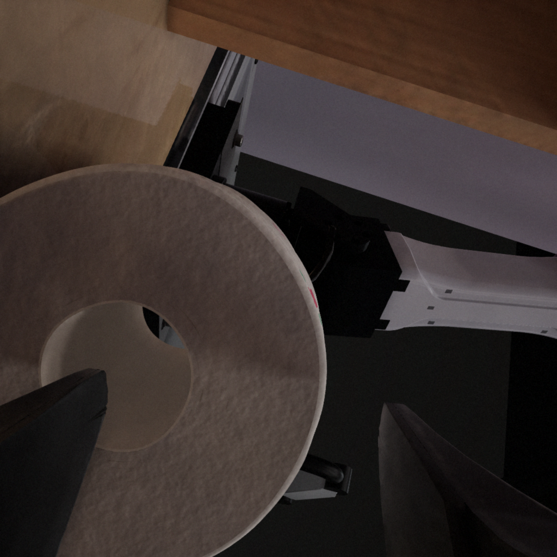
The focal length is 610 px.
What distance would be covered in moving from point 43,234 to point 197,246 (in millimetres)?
38

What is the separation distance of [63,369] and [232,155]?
383mm

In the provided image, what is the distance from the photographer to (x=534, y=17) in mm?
334

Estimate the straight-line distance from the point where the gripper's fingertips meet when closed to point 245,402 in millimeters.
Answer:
17

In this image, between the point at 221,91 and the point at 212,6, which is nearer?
the point at 212,6

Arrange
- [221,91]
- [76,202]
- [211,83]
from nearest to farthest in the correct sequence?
[76,202] → [211,83] → [221,91]

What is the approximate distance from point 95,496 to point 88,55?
0.147m

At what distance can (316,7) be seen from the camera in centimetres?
30.7

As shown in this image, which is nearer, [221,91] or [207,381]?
[207,381]

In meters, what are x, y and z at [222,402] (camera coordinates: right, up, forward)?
(-0.014, -0.032, 0.157)

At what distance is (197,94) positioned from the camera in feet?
1.480

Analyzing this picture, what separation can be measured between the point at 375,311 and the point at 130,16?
0.266 meters

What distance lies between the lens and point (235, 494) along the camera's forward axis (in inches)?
6.27

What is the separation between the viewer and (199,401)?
157 mm

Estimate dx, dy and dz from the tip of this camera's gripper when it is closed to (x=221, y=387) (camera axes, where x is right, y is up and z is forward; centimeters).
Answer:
(-0.8, -0.5, 1.5)

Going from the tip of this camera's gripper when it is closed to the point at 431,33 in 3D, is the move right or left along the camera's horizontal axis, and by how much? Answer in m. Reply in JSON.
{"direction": "right", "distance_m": 0.086}

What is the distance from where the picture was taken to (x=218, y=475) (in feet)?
0.521

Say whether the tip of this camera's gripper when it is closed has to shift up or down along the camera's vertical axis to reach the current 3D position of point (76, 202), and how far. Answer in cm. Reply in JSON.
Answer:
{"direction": "up", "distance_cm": 4.2}

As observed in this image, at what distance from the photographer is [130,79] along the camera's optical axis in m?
0.270

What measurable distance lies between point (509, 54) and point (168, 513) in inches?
11.00

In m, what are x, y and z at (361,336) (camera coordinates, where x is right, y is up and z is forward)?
(0.062, -0.043, 0.453)

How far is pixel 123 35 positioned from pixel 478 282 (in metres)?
0.310

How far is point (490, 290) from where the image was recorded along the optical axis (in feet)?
1.477

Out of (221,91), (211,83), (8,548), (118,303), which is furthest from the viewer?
(221,91)

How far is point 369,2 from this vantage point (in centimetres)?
31.5

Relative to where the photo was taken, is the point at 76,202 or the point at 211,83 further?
the point at 211,83

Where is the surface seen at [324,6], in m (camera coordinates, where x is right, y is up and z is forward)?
(0.023, 0.137, 0.308)
